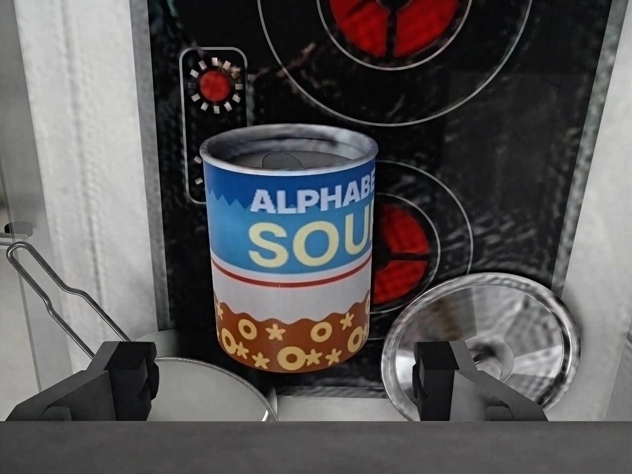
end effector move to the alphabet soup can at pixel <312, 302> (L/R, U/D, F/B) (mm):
8 right, then 1 up, then 34 forward
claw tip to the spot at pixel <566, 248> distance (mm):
157
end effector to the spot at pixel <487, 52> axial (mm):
96
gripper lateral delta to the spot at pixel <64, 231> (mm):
107 left
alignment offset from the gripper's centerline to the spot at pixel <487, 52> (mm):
78 right, then 81 up
